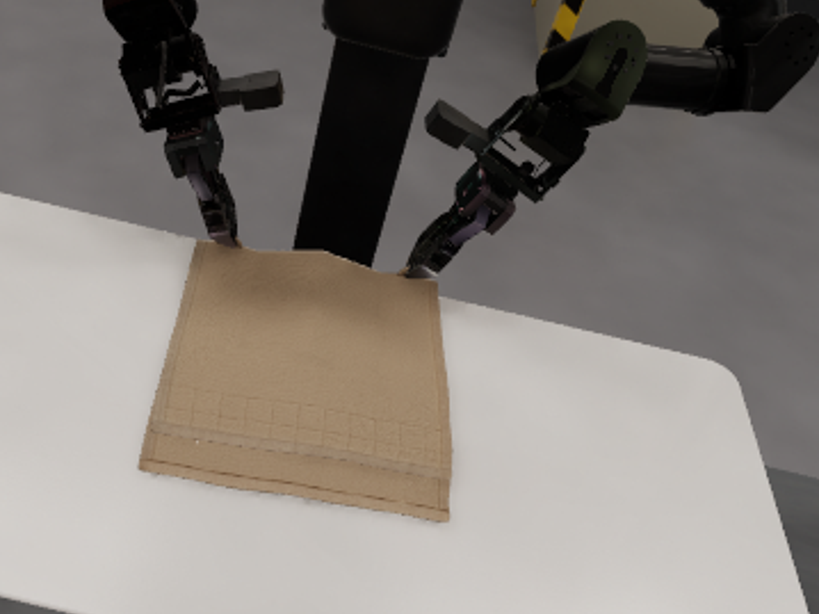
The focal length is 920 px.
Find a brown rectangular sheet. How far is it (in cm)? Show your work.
Pixel: (277, 334)
Edges: (166, 352), (449, 397)
Size in pixels = √((449 − 166)² + (397 − 352)²) = 287 px
Physical size ≈ 33.7 cm
Depth = focal length × physical size ÷ size in pixels = 920 × 33.7 ÷ 287 = 108.0 cm
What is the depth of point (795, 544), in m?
2.13
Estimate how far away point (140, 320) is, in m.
1.11
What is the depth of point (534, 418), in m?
1.10
